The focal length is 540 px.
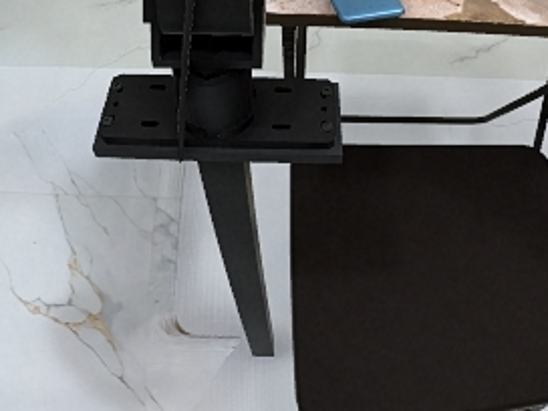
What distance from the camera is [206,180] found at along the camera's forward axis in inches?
20.02

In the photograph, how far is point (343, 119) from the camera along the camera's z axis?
1.351m

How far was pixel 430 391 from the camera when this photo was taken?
1.951ft

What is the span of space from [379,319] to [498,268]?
0.174 metres

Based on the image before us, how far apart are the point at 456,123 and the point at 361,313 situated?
33.85 inches

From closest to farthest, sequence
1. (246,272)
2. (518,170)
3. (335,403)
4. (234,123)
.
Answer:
1. (234,123)
2. (335,403)
3. (246,272)
4. (518,170)

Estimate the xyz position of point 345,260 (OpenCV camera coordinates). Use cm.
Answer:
(8.9, 7.1, 68.5)

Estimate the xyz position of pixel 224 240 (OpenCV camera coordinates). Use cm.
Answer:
(-5.6, 4.0, 61.6)

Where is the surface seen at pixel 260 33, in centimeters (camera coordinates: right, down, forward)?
(-1.2, -11.8, 36.6)

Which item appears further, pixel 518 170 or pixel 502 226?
pixel 518 170

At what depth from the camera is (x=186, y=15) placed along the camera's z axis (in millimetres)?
346

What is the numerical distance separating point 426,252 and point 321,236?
0.450ft

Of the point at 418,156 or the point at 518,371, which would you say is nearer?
the point at 518,371

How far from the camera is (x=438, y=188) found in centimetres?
73.4

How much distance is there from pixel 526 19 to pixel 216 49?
384 mm

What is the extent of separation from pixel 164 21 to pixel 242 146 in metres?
0.122

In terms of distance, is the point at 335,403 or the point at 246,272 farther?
the point at 246,272

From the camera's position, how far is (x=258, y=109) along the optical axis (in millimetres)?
447

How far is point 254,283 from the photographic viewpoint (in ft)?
2.369

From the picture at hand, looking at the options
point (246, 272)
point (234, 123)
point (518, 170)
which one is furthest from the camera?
point (518, 170)

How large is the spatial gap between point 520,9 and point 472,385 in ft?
1.497

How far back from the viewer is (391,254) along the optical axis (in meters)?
0.686

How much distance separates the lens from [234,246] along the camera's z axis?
2.061 ft
